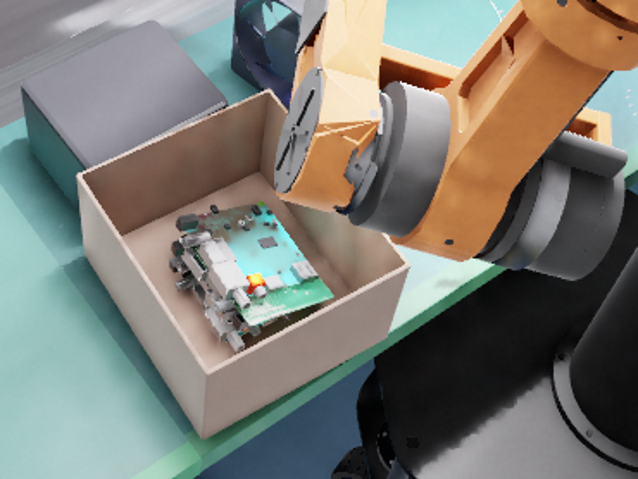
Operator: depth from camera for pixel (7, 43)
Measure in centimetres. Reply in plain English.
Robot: The photo places pixel (7, 43) at a depth of 112.9 centimeters.
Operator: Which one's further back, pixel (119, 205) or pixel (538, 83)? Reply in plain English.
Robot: Looking at pixel (119, 205) and pixel (538, 83), the one further back is pixel (119, 205).
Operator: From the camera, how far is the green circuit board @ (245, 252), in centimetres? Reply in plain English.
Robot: The distance between the lens and the green circuit board @ (245, 252) is 97.5 centimeters.
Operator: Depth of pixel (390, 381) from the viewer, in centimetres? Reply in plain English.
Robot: Relative to the camera, pixel (390, 381) sits at a depth of 126.4 centimeters.
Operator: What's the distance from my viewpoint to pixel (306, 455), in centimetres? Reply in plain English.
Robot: Pixel (306, 455) lies at roughly 163.5 centimeters from the camera.
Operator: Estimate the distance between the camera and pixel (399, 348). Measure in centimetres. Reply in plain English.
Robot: The distance between the lens and pixel (399, 348) is 128.6 centimeters.
